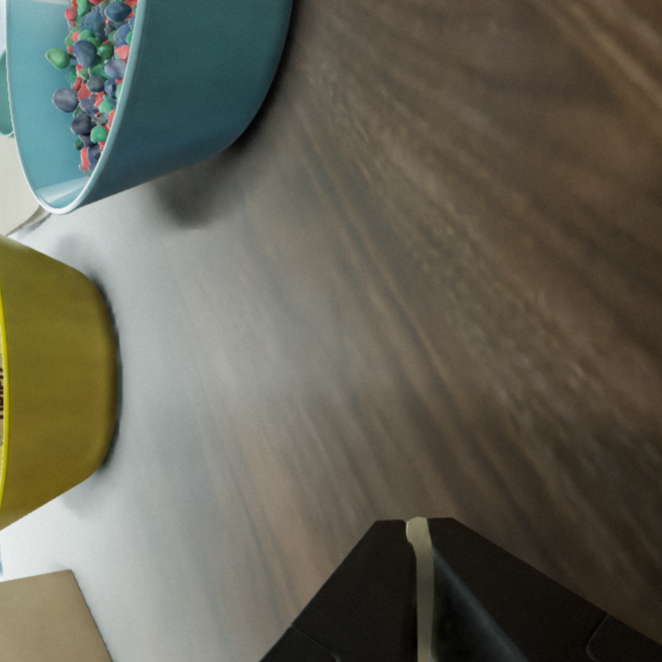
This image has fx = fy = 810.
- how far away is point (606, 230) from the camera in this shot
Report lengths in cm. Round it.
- Point (606, 230) sits about 18 centimeters away.
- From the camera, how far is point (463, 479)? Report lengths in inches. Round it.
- It's 9 inches away.
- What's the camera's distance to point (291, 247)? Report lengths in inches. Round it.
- Looks like 11 inches.
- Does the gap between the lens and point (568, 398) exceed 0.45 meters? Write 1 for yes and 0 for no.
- 0
